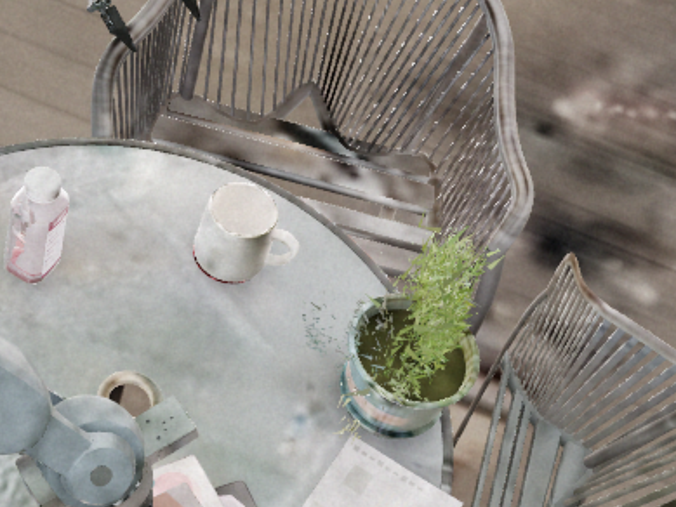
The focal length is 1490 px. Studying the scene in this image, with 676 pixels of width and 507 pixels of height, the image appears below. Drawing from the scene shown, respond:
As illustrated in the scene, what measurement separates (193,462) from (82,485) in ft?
1.416

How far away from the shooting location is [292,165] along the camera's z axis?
93.20 inches

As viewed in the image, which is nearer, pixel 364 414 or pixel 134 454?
pixel 134 454

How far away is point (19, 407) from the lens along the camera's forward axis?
1.170 m

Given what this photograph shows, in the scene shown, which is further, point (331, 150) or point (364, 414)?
point (331, 150)

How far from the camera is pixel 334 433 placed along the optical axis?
1.692 m

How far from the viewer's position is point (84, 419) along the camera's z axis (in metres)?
1.224

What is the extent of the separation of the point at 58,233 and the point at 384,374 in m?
0.419

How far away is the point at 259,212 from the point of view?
187.0 centimetres

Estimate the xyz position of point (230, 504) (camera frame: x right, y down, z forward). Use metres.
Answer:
(-0.120, 0.279, 1.647)

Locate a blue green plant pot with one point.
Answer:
(395, 395)

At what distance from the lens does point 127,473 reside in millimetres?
1227

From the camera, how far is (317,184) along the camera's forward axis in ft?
7.760

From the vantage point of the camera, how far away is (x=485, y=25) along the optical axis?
89.28 inches

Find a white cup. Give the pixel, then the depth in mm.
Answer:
(251, 209), 1875 mm

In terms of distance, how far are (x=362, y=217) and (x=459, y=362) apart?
611 millimetres

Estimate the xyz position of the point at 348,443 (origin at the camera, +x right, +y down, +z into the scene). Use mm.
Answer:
(12, 225, 1763)

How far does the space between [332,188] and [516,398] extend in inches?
17.72

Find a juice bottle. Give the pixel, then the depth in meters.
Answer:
[42, 228], 1.698 meters
